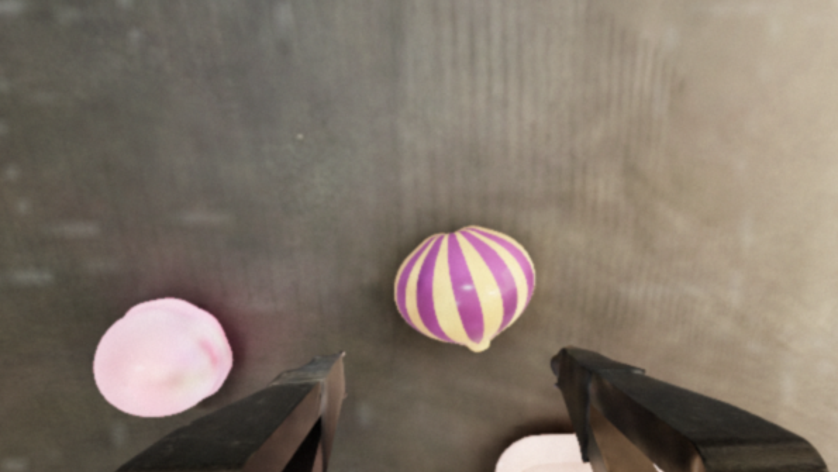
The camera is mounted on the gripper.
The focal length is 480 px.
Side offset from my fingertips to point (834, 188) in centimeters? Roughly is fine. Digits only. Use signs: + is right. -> 16
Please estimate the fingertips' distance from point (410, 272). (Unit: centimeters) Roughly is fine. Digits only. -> 4
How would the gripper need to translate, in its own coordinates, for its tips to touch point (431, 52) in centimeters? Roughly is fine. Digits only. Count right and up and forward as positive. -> (0, 9, 7)
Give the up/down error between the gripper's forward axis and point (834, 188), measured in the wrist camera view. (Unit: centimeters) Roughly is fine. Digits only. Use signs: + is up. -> 4
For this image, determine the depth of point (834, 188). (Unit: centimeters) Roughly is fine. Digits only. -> 20
